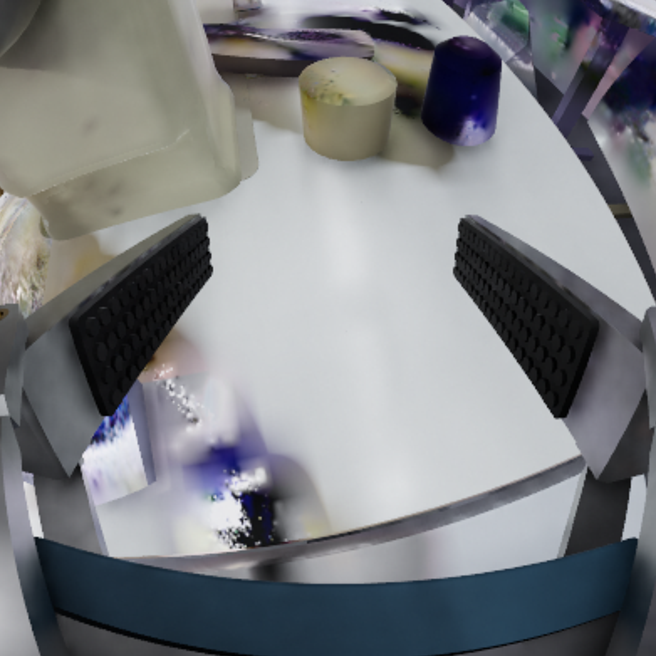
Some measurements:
(1) The dark purple tapered cylinder at (463, 91) from the beige cylinder at (353, 109), distance?
(A) 11 centimeters (B) 8 centimeters (C) 5 centimeters (D) 17 centimeters
Solution: B
(2) Is the beige cylinder at (353, 109) less than 31 centimeters from the camera?
(A) No (B) Yes
Solution: B
(3) is the dark purple tapered cylinder at (463, 91) further away than 10 centimeters from cam
(A) No (B) Yes
Solution: B
(4) Is the distance from the camera to the surface at (66, 624) greater than the distance to the surface at (232, 155)?
(A) No (B) Yes
Solution: A
(5) How much distance separates the camera from the surface at (64, 158)?
(A) 4 centimeters (B) 8 centimeters (C) 14 centimeters
Solution: C
